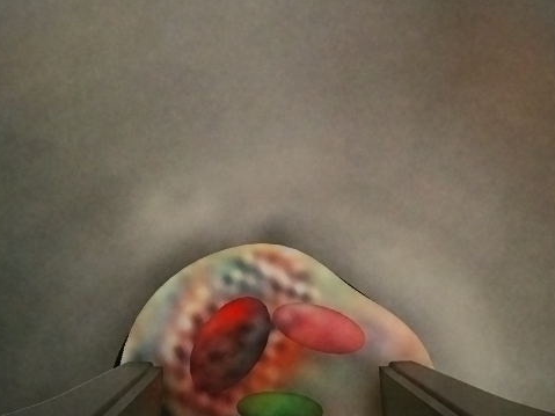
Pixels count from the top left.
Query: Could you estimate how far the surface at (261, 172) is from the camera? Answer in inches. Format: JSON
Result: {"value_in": 4.9}
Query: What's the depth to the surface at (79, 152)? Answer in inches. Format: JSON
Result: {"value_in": 4.6}
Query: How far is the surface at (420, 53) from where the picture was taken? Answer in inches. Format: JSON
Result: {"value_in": 4.7}
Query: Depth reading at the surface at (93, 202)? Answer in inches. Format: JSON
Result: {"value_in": 4.8}
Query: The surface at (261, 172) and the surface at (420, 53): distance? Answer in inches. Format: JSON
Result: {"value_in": 1.0}
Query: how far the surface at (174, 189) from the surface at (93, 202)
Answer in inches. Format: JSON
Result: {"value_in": 0.4}
